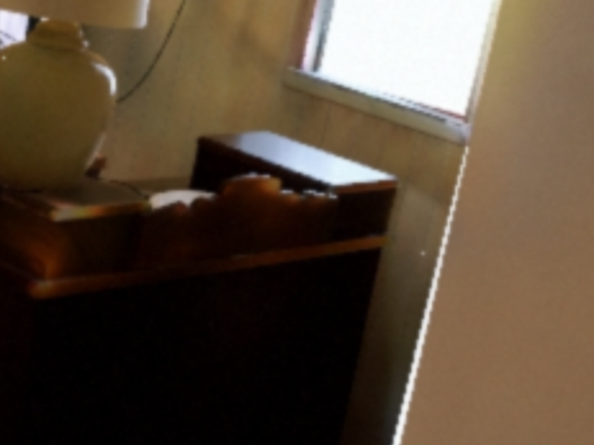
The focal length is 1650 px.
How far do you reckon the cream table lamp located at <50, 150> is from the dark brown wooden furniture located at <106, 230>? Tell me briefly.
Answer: Around 17 cm, point to point.
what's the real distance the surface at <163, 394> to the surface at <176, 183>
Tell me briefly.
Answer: approx 63 cm
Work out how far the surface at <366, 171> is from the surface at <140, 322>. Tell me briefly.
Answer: 73 cm
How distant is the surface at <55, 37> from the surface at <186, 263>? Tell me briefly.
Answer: Roughly 50 cm.
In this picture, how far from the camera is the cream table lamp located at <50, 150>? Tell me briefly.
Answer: Somewhere near 279 cm.
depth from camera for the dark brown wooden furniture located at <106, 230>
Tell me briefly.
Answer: Its depth is about 285 cm.
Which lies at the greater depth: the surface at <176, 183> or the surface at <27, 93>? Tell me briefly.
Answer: The surface at <176, 183> is further.
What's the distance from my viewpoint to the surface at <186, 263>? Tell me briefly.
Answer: 302 cm from the camera.
